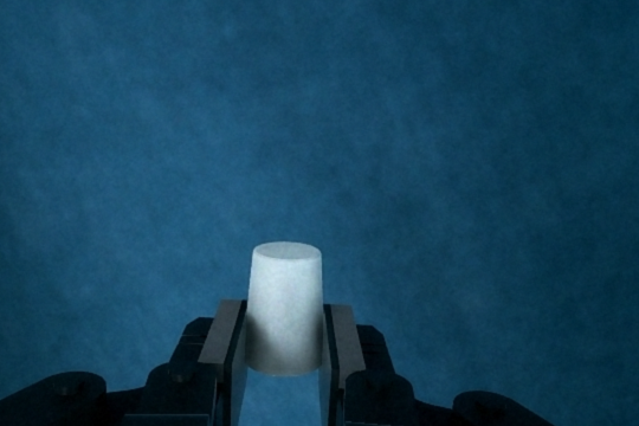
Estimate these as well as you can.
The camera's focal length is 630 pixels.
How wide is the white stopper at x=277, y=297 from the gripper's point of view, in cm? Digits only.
1.7

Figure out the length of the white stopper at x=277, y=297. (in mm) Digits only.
31

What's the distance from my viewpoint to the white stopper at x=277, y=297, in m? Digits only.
0.140

